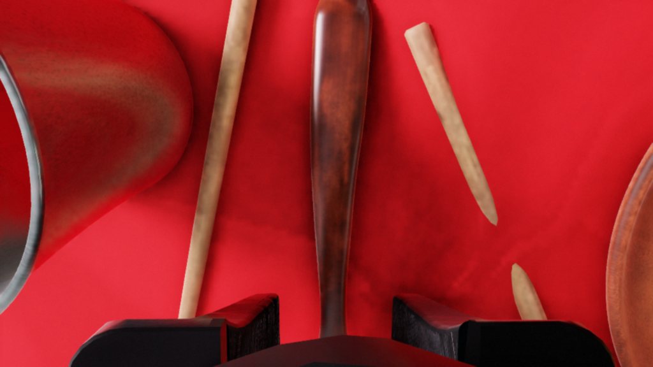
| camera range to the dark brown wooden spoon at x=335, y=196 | 0.143 metres |
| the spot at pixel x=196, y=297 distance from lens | 0.174 metres |
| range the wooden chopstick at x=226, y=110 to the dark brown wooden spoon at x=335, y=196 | 0.041 metres |
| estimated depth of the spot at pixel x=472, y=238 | 0.146 metres |
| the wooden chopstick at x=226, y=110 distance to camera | 0.151 metres |
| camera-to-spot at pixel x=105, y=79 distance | 0.112 metres |
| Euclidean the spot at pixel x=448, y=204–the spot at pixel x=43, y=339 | 0.150 metres |
